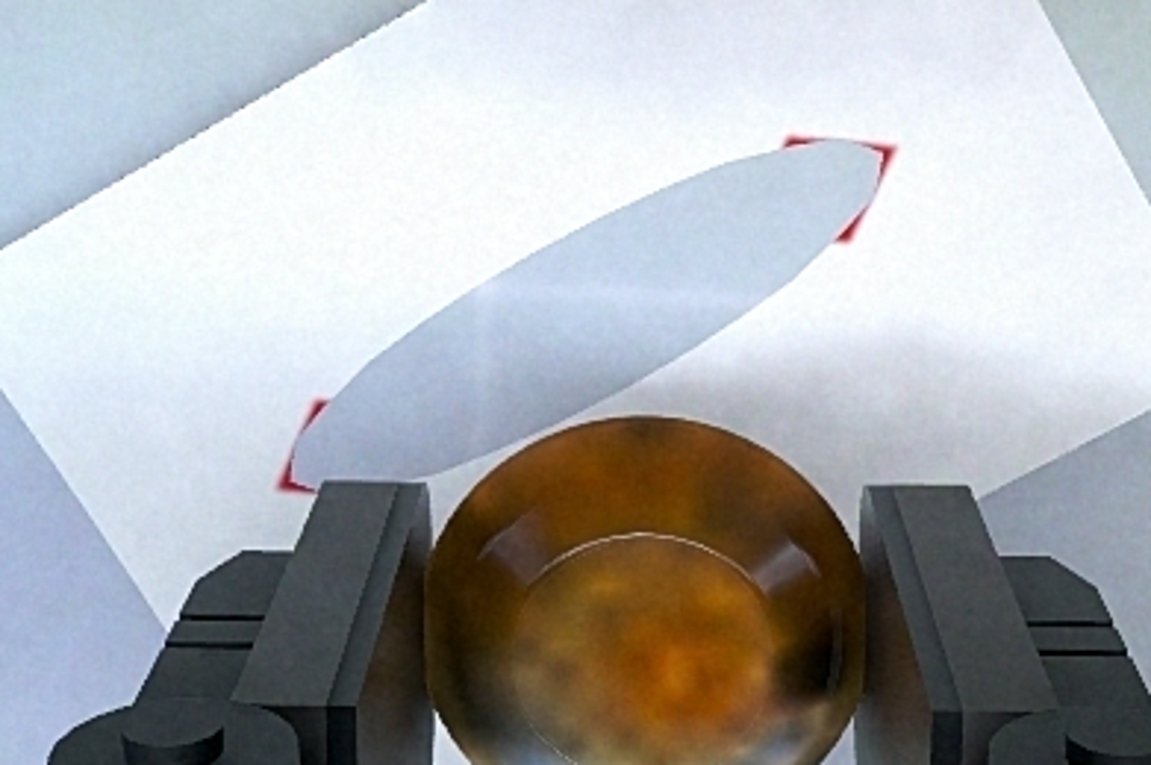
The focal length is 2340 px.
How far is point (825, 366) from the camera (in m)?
0.188
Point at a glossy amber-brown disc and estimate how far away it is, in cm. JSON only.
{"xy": [560, 622], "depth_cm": 15.0}
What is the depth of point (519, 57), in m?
0.183
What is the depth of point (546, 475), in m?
0.150
